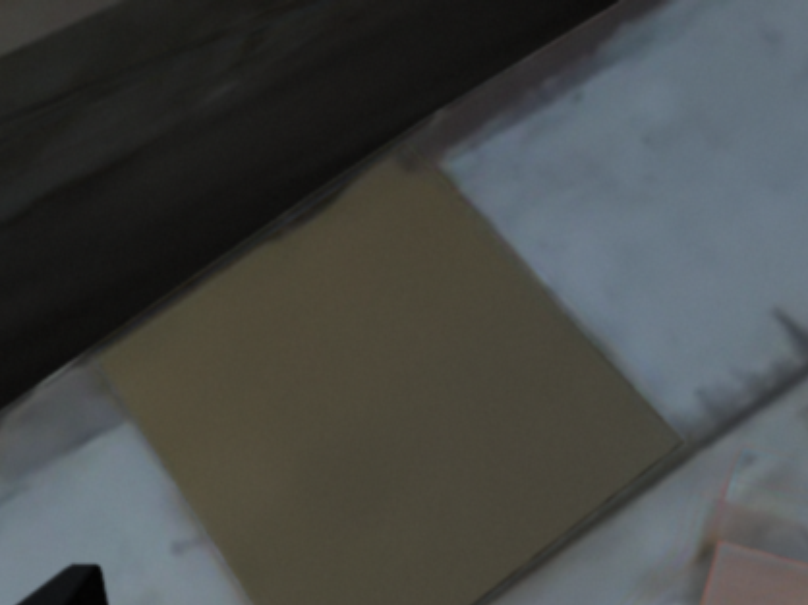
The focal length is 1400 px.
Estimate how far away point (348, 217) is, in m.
0.437
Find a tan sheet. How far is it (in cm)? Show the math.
Pixel: (312, 451)
Endpoints: (210, 538), (537, 285)
Size in pixels = √((537 − 210)² + (538 − 285)²) = 413 px
Actual size ≈ 12.1 cm
Depth = focal length × actual size / size in pixels = 1400 × 12.1 / 413 = 41.0 cm
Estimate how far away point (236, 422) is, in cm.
41.6
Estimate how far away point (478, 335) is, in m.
0.413
